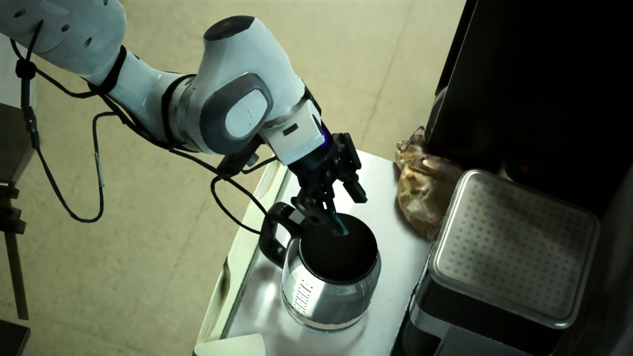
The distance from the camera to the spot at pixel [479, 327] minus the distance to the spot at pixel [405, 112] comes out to -1.64 m.
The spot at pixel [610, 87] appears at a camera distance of 2.01 m.
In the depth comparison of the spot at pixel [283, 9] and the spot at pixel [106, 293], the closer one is the spot at pixel [106, 293].
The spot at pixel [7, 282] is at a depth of 2.98 m.
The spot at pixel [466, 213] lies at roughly 1.79 m from the camera.
